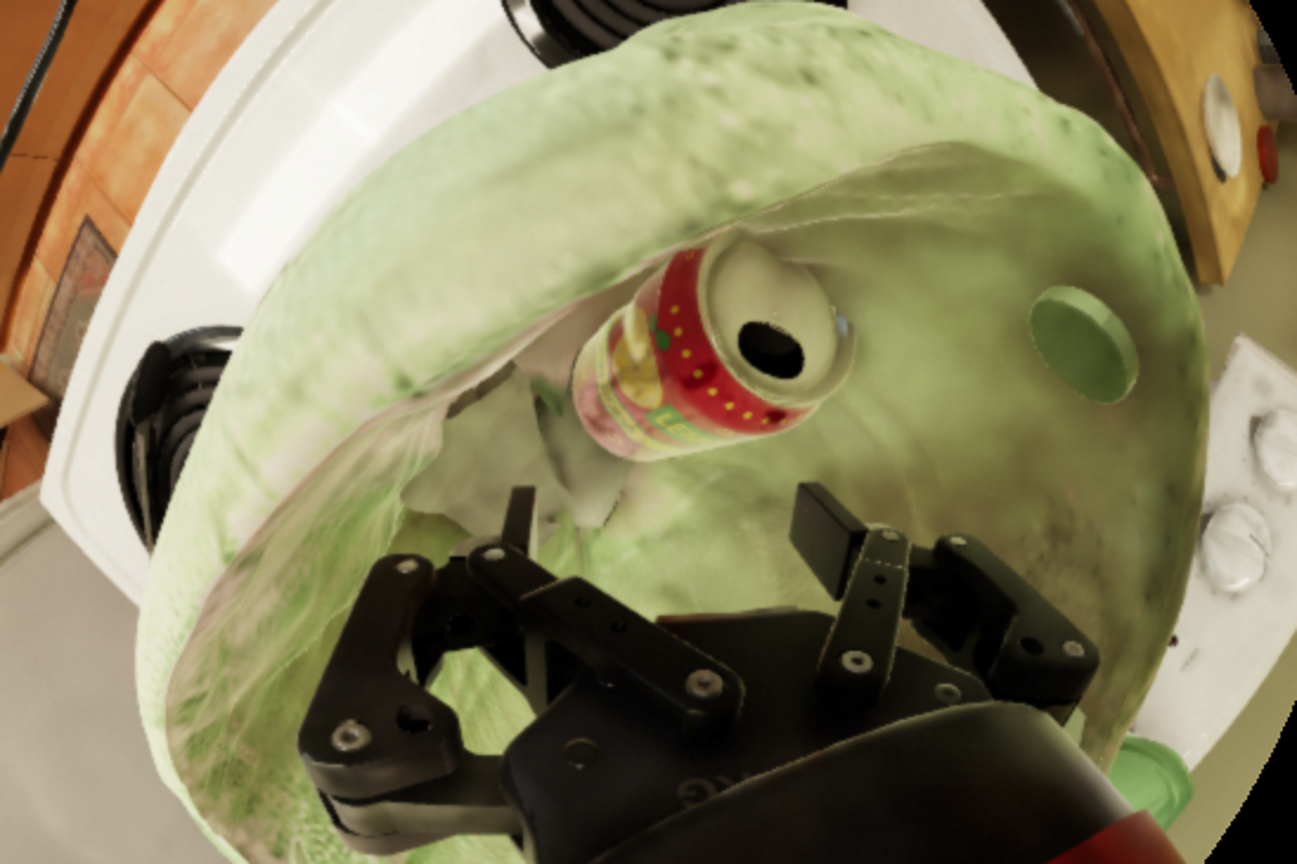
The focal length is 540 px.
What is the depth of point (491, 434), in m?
0.238
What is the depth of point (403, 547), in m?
0.259
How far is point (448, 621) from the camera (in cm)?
10.6
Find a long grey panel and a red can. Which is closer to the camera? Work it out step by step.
Long grey panel: at (5, 533), depth ≈ 37.8 cm
Red can: at (715, 356), depth ≈ 13.5 cm
Comparison: 13.5 < 37.8
Closer: red can
